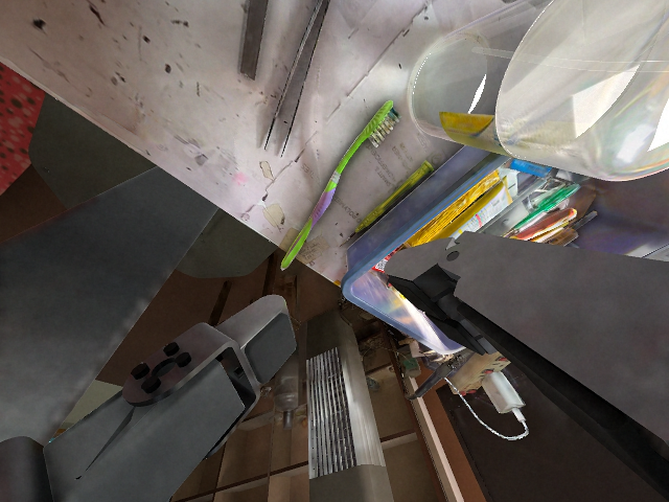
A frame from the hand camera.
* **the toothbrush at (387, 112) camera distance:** 16.3 cm
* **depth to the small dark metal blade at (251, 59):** 14.2 cm
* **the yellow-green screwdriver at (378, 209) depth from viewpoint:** 21.6 cm
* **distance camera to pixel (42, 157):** 46.3 cm
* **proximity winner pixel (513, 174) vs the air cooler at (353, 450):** pixel (513, 174)
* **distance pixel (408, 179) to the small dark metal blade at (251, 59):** 15.7 cm
